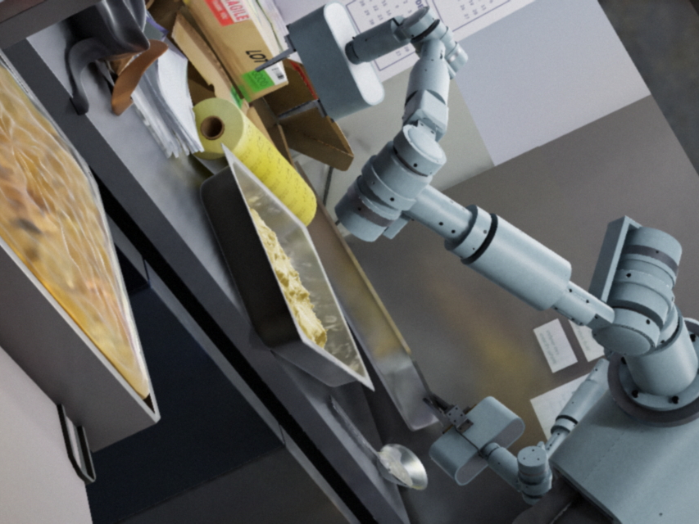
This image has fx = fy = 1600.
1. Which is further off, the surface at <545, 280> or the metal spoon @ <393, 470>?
metal spoon @ <393, 470>
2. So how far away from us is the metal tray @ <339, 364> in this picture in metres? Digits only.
2.52
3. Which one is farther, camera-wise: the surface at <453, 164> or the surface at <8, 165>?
surface at <453, 164>
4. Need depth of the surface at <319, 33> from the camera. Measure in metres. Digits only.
2.28
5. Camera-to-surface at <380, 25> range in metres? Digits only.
2.22
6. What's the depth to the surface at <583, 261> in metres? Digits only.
3.16
